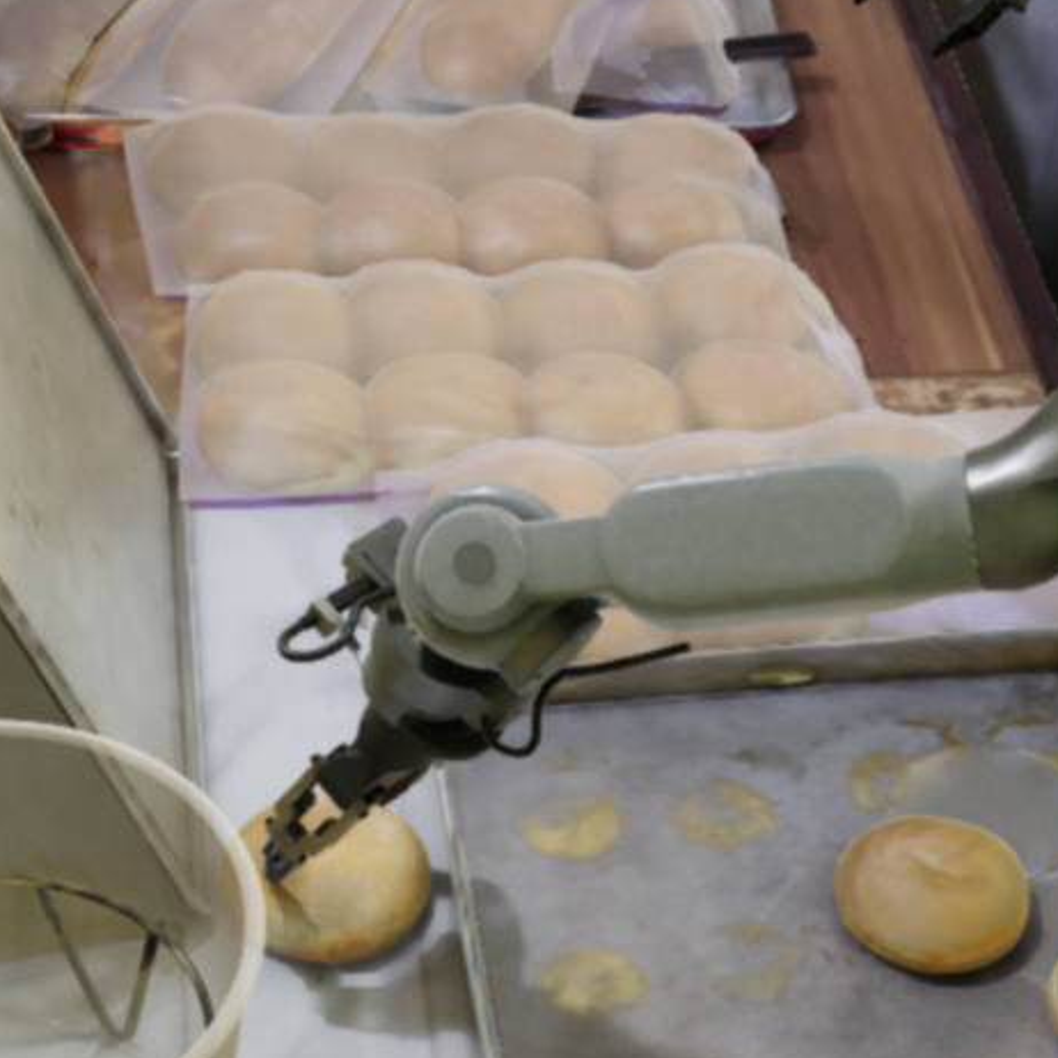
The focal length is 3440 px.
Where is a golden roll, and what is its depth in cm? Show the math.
Pixel: (928, 894)
Edges: (836, 894), (1028, 894)
Span in the image = 1028 - 836 = 192 px
Actual span ~ 11.0 cm
Distance from the camera = focal length * actual span / span in the image = 3440 * 11.0 / 192 = 197.1 cm
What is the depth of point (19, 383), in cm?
203.3
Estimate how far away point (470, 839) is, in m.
2.03
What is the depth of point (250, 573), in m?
2.23
